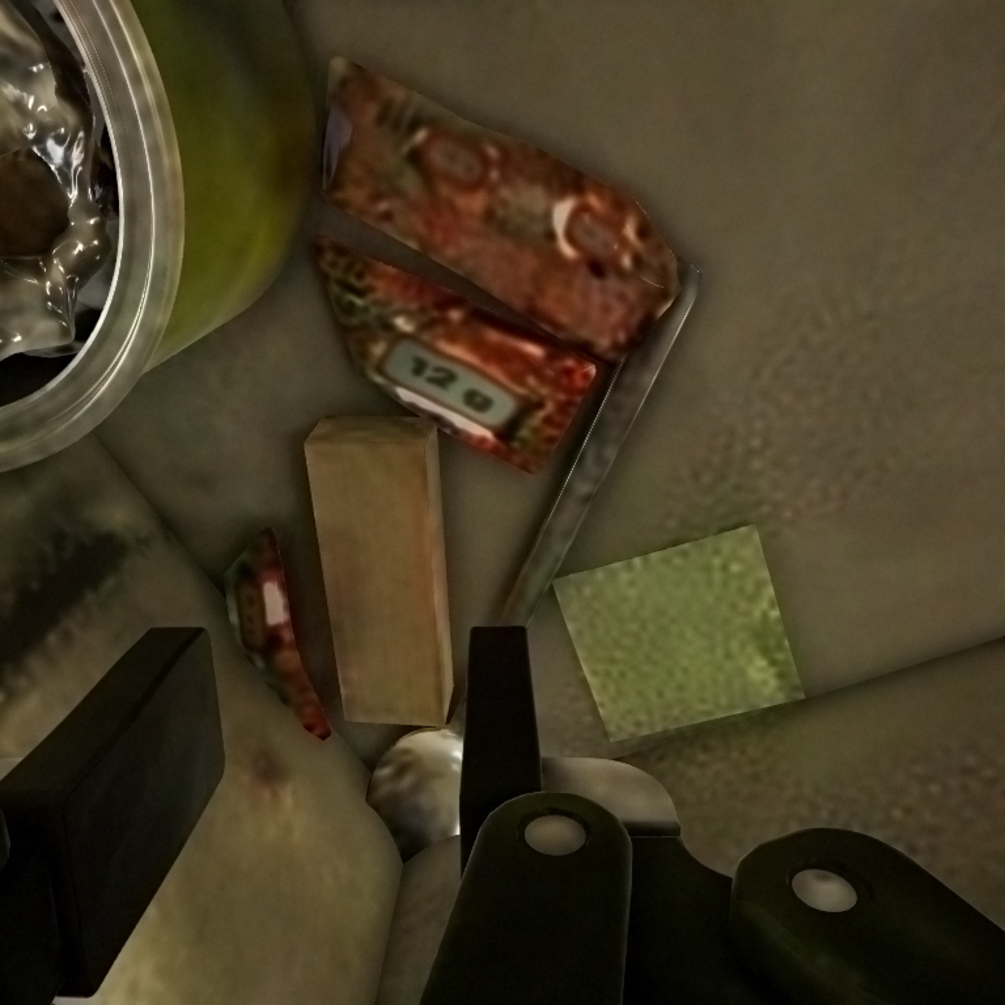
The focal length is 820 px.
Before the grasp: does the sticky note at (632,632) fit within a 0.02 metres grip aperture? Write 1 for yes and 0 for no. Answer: 0
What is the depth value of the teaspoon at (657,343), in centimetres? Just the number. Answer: 15.8
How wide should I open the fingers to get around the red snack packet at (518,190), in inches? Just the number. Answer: 1.0
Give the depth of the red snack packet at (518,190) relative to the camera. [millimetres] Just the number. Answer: 146
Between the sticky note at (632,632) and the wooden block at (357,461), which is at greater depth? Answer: sticky note
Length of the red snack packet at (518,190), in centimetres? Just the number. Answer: 7.0
